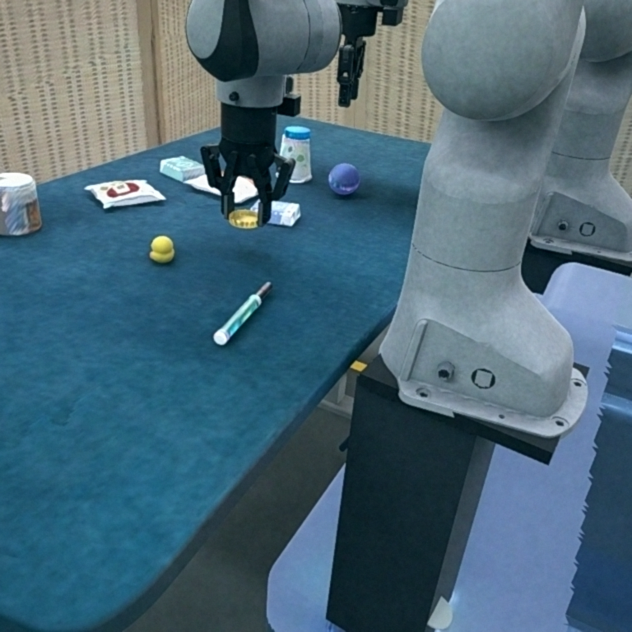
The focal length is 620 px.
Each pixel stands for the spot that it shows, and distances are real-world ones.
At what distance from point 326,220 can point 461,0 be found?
63.7 cm

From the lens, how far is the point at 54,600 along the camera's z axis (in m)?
0.428

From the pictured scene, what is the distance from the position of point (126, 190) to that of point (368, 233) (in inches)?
16.22

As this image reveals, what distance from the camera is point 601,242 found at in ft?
3.235

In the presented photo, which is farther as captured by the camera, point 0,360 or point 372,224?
point 372,224

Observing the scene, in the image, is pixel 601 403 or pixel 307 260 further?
pixel 307 260

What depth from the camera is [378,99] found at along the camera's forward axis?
192.6cm

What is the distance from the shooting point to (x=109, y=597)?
43.3 centimetres

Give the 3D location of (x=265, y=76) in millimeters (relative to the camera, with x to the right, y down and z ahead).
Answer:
(-63, -298, 777)

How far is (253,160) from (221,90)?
9.8cm

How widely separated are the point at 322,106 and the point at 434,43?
1626 millimetres

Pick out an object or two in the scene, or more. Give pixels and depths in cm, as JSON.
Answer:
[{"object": "purple ball", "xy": [341, 177], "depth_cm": 113.7}, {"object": "yellow duck", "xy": [164, 253], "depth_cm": 86.8}, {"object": "white snack packet", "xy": [139, 190], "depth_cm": 105.3}, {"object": "yellow lid", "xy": [243, 215], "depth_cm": 93.4}]

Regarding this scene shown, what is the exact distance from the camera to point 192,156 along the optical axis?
4.305 ft

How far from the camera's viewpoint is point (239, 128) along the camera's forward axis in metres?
0.811

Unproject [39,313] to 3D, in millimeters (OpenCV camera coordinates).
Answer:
(-328, -2, 741)

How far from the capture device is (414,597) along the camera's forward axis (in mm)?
780

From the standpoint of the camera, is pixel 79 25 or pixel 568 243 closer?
pixel 568 243

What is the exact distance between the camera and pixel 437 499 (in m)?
0.692
